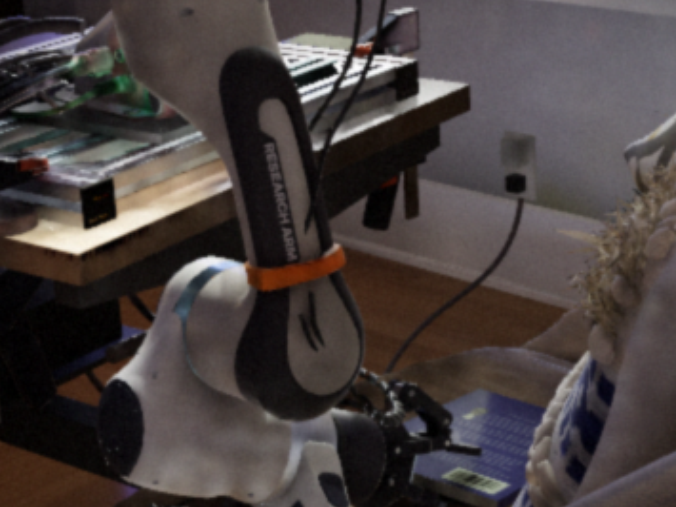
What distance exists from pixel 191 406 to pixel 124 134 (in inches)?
16.67

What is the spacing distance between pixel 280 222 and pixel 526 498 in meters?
0.252

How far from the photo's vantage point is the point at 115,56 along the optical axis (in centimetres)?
163.0

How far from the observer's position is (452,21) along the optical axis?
3.219 m

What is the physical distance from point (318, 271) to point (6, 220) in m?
0.387

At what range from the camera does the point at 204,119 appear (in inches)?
46.52

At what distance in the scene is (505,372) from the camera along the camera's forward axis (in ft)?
5.672

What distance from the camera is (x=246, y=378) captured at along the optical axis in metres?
1.192

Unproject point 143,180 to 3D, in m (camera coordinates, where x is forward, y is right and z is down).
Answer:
(1.537, -0.174, -0.066)

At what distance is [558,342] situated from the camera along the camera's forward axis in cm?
185.9

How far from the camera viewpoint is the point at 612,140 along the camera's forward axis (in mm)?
3027

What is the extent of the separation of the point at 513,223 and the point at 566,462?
2.081 meters

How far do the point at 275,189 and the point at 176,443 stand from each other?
0.203 meters

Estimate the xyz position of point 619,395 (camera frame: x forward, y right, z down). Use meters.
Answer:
(1.058, 0.173, 0.087)

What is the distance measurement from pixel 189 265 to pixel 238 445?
5.56 inches

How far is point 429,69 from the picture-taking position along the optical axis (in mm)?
3295

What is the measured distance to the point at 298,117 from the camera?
1.188 meters

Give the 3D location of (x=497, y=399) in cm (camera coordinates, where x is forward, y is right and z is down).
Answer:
(164.5, 15.3, 13.9)
